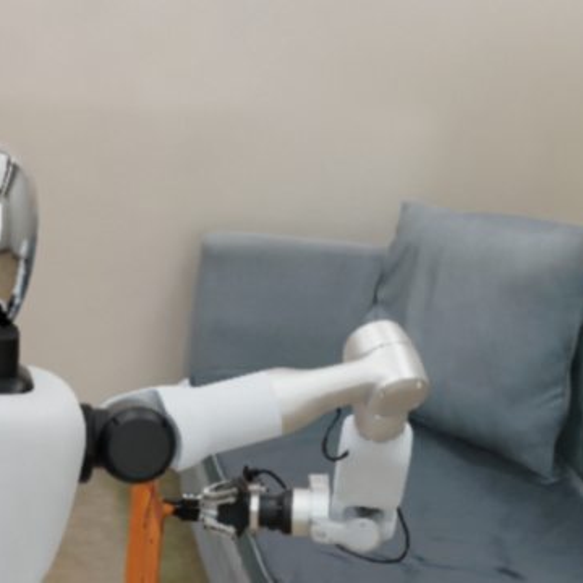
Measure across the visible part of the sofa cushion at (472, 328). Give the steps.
Actual size ≈ 47.5 cm
Endpoints: (450, 437), (497, 214)
Size in pixels = √((497 − 450)² + (437 − 214)²) = 228 px
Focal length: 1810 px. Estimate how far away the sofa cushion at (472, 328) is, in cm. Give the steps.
Distance from the camera = focal length × actual size ÷ size in pixels = 1810 × 47.5 ÷ 228 = 377.1 cm
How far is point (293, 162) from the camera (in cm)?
412.8
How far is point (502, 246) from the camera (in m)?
3.69
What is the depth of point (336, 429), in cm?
368.3
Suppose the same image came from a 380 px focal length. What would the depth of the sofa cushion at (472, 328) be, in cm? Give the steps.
Distance from the camera = focal length × actual size ÷ size in pixels = 380 × 47.5 ÷ 228 = 79.2 cm
